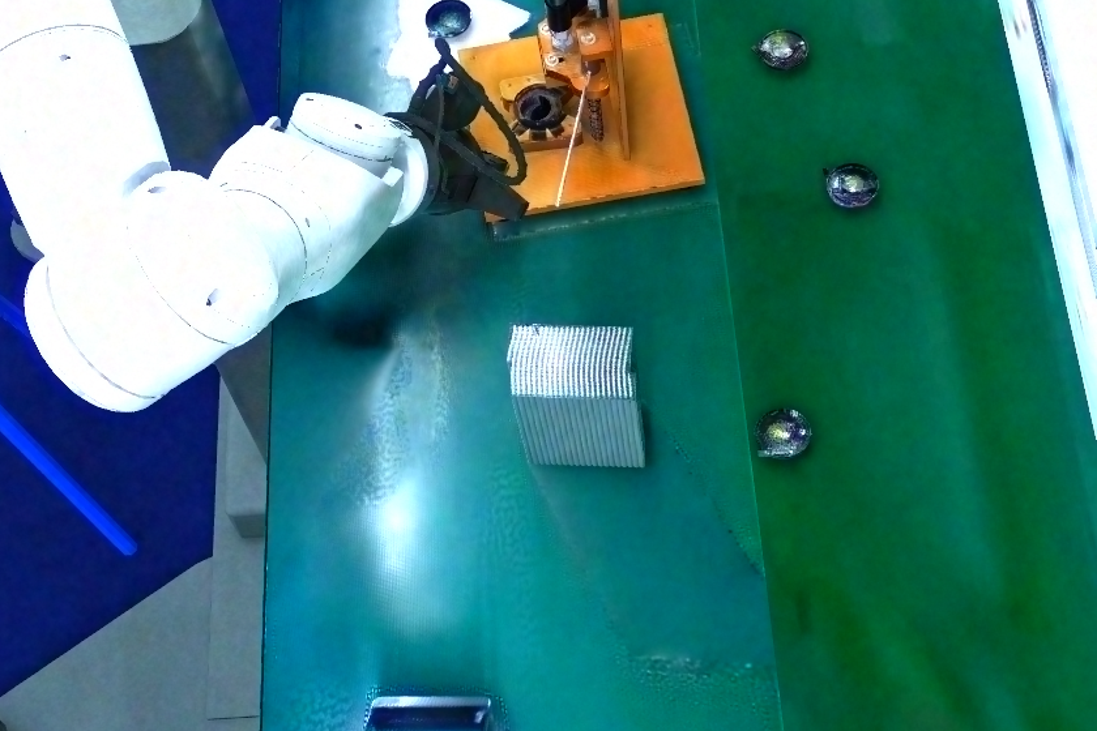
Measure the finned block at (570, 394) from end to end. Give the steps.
Real size: about 9.6 cm
Endpoints: (509, 394), (641, 394)
Apparent size = 641 - 509 = 132 px
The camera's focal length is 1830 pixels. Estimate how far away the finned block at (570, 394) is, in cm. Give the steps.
Distance = focal length * real size / apparent size = 1830 * 9.6 / 132 = 133.1 cm
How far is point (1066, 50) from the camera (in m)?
0.91
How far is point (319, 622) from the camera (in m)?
1.39
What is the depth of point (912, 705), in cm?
129.9
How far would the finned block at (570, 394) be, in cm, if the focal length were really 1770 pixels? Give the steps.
Distance = focal length * real size / apparent size = 1770 * 9.6 / 132 = 128.7 cm
